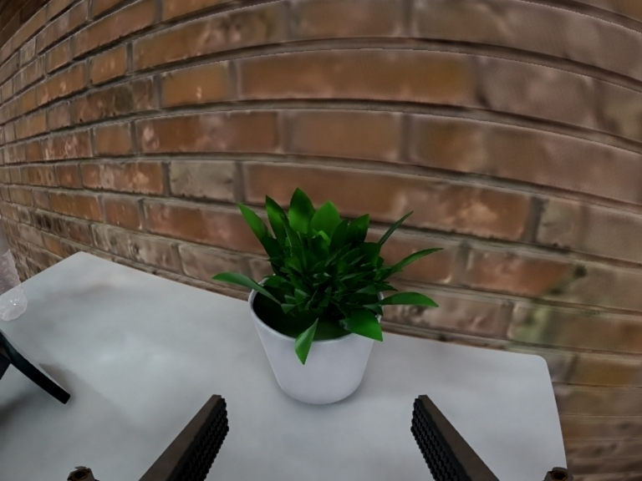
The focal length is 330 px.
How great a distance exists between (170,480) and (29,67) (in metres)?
0.852

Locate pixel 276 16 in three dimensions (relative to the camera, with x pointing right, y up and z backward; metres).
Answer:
(-0.046, 0.231, -0.284)

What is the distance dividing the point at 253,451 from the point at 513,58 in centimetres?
40.5

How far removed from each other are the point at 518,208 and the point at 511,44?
6.03 inches

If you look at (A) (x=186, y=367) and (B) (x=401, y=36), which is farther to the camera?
(A) (x=186, y=367)

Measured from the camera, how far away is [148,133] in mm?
394

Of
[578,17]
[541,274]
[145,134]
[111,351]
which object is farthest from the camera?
[145,134]

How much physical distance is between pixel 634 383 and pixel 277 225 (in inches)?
20.28

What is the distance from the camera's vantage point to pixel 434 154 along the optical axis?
0.287 meters

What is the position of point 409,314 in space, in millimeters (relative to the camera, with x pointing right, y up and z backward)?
(100, -84, -359)

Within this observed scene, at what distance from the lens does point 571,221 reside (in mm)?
258

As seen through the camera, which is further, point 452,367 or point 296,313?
point 452,367

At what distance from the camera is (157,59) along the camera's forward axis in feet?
1.144

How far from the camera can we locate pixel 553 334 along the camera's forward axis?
30.4cm

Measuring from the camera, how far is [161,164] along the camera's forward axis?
1.324ft

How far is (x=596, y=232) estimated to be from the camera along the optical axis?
251mm

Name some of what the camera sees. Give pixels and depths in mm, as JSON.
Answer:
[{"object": "green plant", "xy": [333, 310], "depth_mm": 256}]

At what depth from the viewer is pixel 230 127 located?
0.349m
